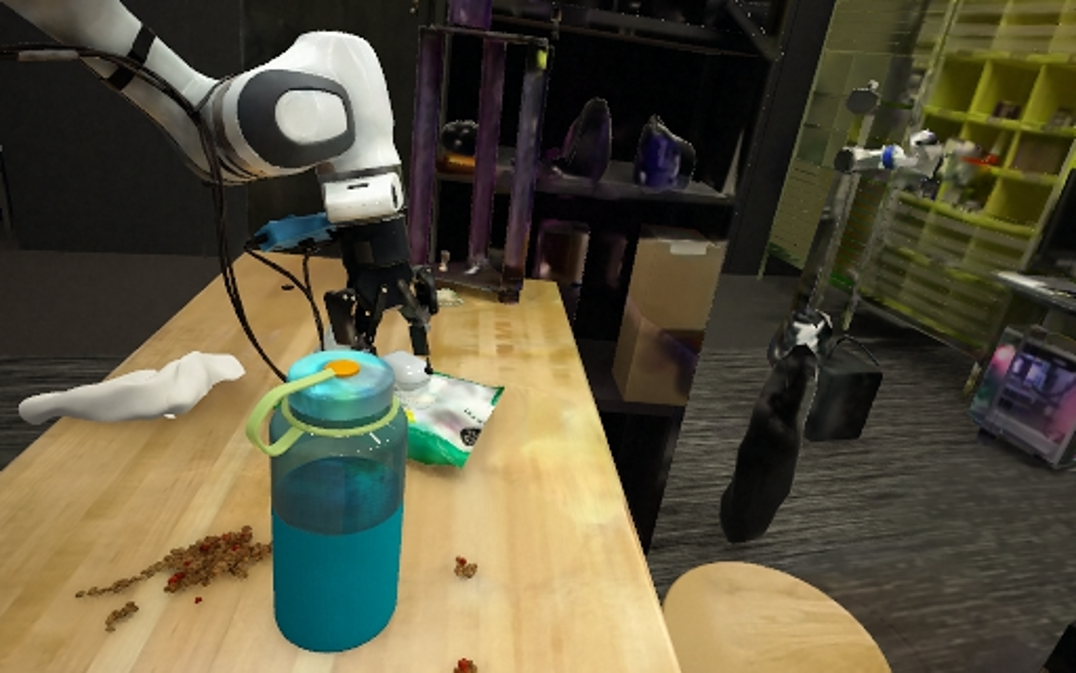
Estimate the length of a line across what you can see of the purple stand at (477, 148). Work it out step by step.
Actual span ≈ 22.1 cm
Opposite edges: (412, 140), (537, 157)
Span in pixels = √((537 − 412)² + (157 − 140)²) = 126 px
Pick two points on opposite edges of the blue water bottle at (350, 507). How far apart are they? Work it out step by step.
Actual span ≈ 8.8 cm
Opposite edges: (271, 520), (403, 499)
Span in pixels = √((403 − 271)² + (520 − 499)²) = 134 px
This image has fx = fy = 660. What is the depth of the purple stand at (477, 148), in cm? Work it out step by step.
Depth = focal length × actual span / span in pixels = 660 × 22.1 / 126 = 115.8 cm
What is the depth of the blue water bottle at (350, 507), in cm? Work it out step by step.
Depth = focal length × actual span / span in pixels = 660 × 8.8 / 134 = 43.3 cm
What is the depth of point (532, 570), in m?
0.58
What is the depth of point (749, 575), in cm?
109.5
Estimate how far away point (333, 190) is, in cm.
64.5
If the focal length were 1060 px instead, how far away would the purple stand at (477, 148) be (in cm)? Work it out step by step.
Depth = focal length × actual span / span in pixels = 1060 × 22.1 / 126 = 185.9 cm
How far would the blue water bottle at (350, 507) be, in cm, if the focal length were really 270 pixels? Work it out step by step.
Depth = focal length × actual span / span in pixels = 270 × 8.8 / 134 = 17.7 cm
